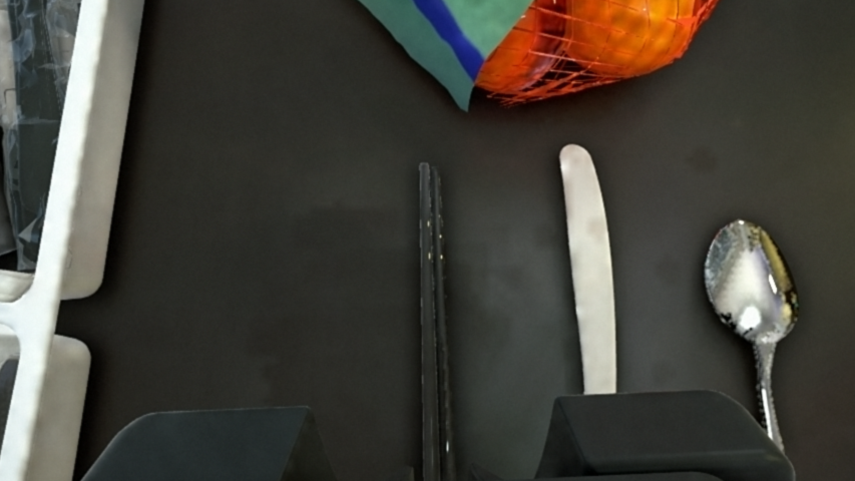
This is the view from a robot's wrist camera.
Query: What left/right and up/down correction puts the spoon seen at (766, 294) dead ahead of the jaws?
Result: Right by 127 mm, up by 38 mm.
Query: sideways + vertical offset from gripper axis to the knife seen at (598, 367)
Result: Right by 63 mm, up by 11 mm.
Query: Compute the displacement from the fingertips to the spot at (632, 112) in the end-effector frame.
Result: Right by 87 mm, up by 97 mm, forward by 106 mm.
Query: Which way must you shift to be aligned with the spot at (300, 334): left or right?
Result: Left.
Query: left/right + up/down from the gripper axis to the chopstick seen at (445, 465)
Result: Right by 2 mm, down by 18 mm.
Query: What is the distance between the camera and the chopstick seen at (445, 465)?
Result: 180 mm.
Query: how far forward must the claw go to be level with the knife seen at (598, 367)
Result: 40 mm.
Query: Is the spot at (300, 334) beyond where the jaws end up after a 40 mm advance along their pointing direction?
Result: Yes.
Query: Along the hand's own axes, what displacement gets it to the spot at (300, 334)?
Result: Left by 56 mm, up by 19 mm, forward by 56 mm.
